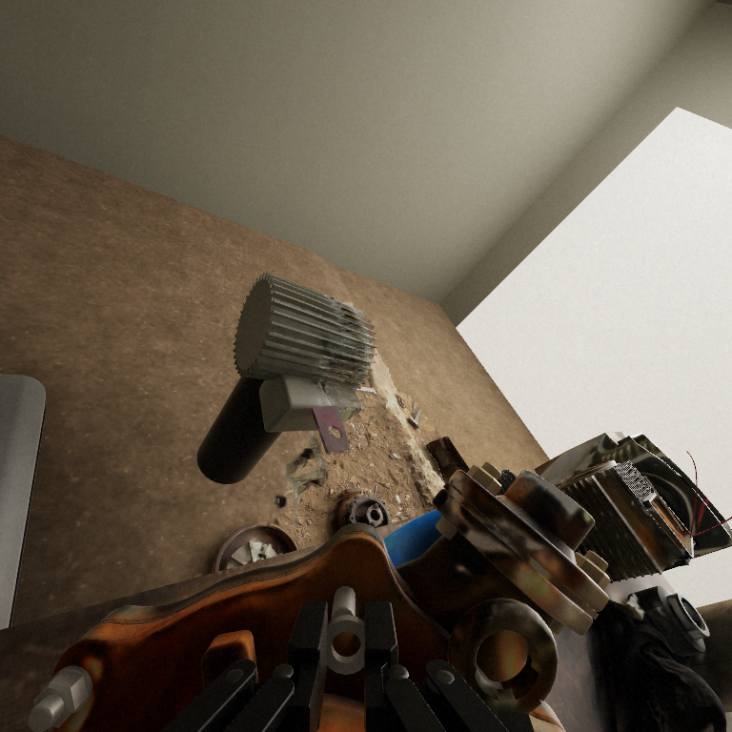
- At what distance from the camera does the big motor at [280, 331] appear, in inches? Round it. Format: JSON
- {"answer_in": 29}
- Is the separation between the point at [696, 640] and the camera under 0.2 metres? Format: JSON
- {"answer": false}
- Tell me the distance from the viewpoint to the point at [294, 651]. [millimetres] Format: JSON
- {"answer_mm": 81}
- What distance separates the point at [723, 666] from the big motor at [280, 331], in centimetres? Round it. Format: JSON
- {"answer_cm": 90}
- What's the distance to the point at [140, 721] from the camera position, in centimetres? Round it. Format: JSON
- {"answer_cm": 12}
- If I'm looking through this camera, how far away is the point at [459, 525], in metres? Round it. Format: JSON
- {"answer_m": 0.14}
